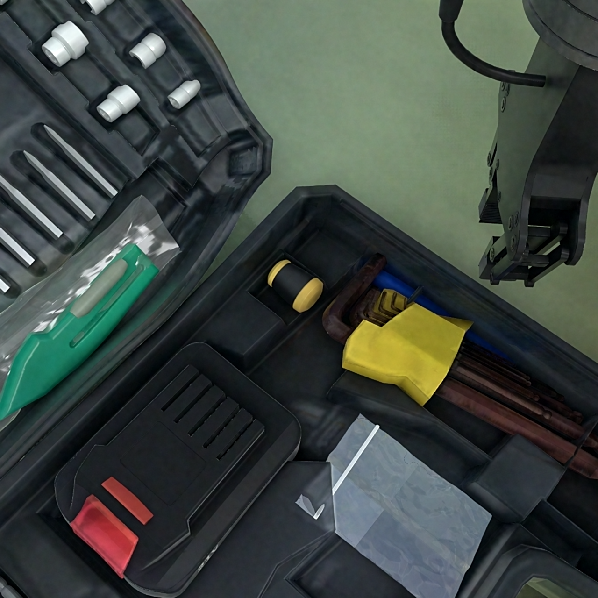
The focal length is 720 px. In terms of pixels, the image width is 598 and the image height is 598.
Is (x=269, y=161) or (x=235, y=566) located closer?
(x=235, y=566)

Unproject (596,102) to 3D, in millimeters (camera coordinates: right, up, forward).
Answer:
(95, 63, 229)

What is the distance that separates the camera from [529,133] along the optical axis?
26.5 centimetres

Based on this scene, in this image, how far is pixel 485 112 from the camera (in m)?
0.464

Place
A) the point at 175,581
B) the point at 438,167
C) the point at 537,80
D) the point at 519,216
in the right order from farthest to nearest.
1. the point at 438,167
2. the point at 175,581
3. the point at 519,216
4. the point at 537,80

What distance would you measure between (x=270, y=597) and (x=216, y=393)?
0.303 ft

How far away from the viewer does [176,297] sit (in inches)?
13.75

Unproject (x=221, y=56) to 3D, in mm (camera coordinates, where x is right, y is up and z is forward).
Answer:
(-40, 124, 366)

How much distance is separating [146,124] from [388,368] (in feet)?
0.576

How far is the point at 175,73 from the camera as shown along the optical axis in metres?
0.375

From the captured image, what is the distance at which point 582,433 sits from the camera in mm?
349

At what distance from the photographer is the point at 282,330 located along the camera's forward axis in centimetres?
37.8

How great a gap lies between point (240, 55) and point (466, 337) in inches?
9.80

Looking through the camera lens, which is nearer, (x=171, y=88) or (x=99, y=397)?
(x=99, y=397)

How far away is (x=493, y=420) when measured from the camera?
0.346 meters

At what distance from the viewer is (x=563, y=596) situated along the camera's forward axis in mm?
308

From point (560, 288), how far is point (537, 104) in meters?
0.178
